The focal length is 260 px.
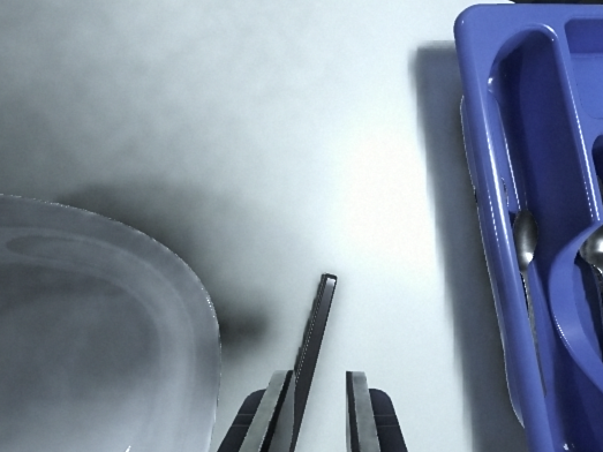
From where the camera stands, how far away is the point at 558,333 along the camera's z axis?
0.175 metres

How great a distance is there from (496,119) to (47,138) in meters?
0.328

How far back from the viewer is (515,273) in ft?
0.449

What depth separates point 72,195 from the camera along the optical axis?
0.643 feet

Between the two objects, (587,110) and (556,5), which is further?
(587,110)

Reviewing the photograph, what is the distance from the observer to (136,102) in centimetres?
19.0

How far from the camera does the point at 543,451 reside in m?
0.142

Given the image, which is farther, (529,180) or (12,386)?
(12,386)

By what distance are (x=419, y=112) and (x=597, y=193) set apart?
12.8cm

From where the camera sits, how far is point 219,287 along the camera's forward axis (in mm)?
194

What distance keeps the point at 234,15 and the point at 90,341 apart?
24.0 centimetres

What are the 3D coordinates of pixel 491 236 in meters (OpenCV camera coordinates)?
(0.120, 0.005, 0.141)

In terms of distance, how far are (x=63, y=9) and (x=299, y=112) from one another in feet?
0.586

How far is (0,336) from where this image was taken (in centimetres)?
19.8

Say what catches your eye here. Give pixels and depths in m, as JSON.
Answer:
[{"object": "utensil", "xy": [597, 277], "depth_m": 0.167}]

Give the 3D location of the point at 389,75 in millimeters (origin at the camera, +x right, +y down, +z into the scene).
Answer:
(74, -124, 179)

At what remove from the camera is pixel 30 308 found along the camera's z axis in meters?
0.197

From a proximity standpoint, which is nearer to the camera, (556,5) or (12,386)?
(556,5)
